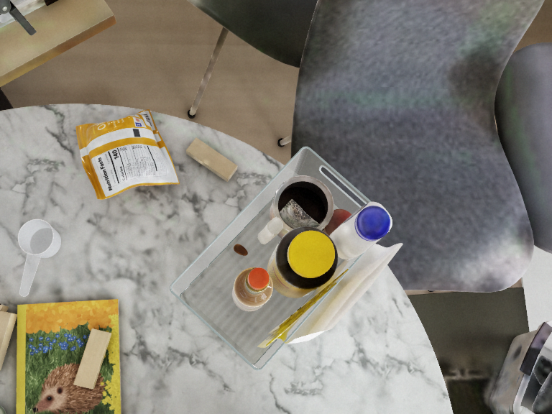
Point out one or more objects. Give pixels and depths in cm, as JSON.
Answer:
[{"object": "wooden block", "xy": [87, 380], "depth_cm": 77.9}, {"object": "snack packet", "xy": [123, 154], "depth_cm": 80.3}]

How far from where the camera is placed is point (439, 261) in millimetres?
1188

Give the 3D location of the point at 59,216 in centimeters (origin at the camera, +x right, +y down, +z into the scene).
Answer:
(-30.2, 1.4, 85.0)

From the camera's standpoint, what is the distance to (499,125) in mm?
1299

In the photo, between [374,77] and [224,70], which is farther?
[224,70]

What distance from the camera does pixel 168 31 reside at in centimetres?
174.7

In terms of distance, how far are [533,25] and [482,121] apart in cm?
79.0

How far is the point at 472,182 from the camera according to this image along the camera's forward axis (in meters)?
1.244

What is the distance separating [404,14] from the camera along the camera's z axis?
1.092 m

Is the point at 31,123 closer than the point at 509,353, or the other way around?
the point at 31,123

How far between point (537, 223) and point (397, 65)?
0.425m

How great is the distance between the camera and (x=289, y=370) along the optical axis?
2.729ft

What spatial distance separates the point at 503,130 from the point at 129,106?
0.975 m

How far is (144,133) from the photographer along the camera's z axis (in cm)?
83.0

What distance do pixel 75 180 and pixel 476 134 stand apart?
0.826m

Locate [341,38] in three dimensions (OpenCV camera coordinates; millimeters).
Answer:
(120, -312, 1130)

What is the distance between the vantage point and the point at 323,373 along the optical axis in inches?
32.89

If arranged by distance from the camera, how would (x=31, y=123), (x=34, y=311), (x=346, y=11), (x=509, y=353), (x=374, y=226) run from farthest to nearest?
(x=509, y=353) > (x=346, y=11) > (x=31, y=123) > (x=34, y=311) > (x=374, y=226)
